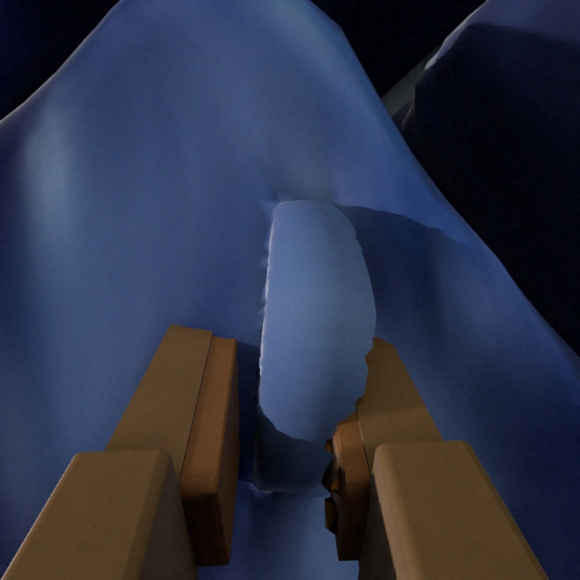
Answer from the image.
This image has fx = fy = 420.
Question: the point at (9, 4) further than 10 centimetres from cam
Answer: yes

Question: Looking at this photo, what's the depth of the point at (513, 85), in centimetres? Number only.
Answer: 7.5

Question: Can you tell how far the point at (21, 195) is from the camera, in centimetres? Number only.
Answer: 5.6

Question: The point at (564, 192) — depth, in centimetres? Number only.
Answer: 7.5

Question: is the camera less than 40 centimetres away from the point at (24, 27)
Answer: yes

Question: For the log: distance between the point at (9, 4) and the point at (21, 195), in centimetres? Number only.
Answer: 17.6

